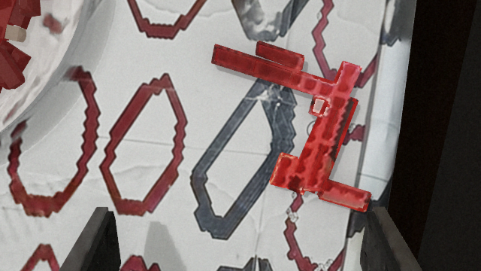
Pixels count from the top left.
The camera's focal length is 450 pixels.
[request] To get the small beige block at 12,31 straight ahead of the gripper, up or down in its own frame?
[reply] up
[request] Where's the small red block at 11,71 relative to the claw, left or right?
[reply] left
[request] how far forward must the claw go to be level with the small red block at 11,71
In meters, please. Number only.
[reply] 0.039
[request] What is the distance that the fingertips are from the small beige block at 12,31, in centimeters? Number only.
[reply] 12.0
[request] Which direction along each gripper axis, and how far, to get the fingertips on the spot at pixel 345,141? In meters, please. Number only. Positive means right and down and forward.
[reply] (0.044, -0.018, 0.039)
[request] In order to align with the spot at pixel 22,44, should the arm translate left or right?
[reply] left
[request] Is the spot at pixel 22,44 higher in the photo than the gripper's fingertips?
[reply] yes
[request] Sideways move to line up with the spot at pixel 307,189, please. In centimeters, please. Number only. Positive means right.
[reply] 2.7
